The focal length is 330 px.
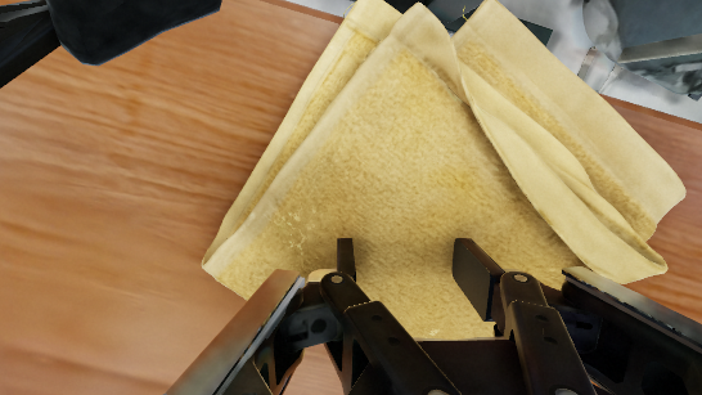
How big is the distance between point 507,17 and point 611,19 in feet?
2.800

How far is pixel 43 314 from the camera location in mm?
193

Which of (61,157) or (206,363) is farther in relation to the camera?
(61,157)

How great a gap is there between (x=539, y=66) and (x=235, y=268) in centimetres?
16.7

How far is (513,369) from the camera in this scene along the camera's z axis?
0.082m

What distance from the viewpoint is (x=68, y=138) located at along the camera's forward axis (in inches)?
6.40

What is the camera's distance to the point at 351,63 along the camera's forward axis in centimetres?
15.3

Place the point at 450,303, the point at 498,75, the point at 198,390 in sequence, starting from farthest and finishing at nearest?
the point at 450,303 → the point at 498,75 → the point at 198,390

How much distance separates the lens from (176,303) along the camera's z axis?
0.194 m

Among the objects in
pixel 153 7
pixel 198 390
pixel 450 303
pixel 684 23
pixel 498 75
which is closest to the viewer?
pixel 153 7

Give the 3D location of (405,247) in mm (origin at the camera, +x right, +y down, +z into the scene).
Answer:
(26, 24, 158)

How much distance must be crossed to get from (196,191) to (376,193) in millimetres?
99

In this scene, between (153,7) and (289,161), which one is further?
(289,161)

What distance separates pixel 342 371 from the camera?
0.102 m

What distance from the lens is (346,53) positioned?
5.99 inches

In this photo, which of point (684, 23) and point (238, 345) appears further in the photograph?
point (684, 23)

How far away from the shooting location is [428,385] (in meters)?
0.069

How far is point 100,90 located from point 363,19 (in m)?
0.134

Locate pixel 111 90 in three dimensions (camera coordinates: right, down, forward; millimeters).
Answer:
(-121, -54, 156)

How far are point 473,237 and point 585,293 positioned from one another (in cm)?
5.8

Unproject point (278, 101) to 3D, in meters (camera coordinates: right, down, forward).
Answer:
(-0.037, -0.049, 0.161)

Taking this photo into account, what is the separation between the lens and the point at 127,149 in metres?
0.166
